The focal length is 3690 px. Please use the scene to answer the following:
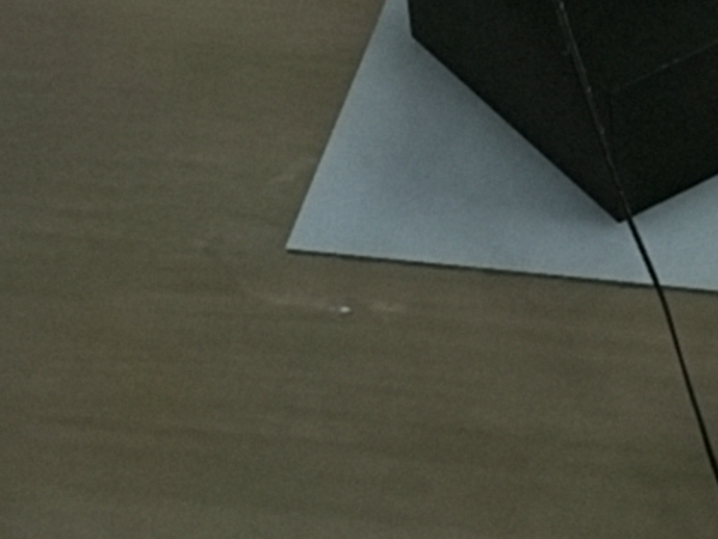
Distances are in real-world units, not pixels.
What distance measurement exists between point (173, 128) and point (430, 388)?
0.613 ft

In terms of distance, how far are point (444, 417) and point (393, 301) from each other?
6.6 cm

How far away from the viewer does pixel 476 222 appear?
138.3cm

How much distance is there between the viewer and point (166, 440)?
51.74 inches

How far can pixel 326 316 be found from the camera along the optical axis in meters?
1.355

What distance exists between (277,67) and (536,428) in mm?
238

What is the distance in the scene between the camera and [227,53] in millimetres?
1479

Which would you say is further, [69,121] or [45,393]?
[69,121]

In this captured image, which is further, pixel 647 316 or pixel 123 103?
pixel 123 103

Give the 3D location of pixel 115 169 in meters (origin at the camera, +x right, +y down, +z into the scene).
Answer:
(-0.094, -0.039, 1.431)

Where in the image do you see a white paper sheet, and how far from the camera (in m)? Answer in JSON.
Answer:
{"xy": [394, 191], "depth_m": 1.401}

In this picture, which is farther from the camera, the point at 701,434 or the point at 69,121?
the point at 69,121

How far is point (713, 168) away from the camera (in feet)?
4.542

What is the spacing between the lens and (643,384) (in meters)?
1.311

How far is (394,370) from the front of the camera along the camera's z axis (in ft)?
4.362

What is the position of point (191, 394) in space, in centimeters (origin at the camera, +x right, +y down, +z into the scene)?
(-6.0, 4.5, 133.1)

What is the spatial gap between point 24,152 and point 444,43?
16.9 cm

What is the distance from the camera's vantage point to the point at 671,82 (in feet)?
4.417
